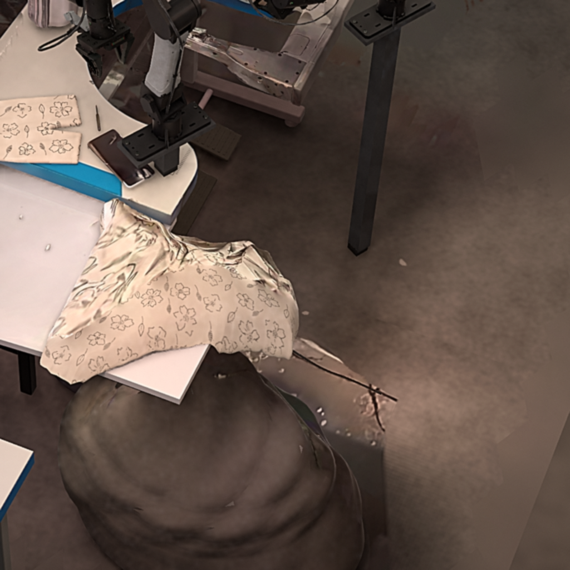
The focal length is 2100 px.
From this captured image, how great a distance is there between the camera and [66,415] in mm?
4840

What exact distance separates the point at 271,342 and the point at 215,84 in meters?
1.426

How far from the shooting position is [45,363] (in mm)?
4375

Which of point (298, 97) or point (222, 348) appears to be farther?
point (298, 97)

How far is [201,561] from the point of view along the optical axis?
15.474ft

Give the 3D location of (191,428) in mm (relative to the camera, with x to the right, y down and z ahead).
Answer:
(-209, 321, 4693)

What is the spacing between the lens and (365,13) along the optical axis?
4.824m

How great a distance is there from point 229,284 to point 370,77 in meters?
0.781

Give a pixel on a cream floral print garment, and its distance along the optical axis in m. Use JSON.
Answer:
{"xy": [31, 116], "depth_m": 4.727}

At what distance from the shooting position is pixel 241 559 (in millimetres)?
4718

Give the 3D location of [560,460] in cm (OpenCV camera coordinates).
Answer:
(67.9, 43.3, 516.4)

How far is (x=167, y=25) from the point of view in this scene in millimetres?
4230

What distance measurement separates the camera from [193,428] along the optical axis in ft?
15.399

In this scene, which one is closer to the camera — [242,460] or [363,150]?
[242,460]

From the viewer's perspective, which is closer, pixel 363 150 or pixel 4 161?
pixel 4 161

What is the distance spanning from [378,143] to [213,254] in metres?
0.769

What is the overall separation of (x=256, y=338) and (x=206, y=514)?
0.429m

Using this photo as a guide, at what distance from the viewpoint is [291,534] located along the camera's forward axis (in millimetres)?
4740
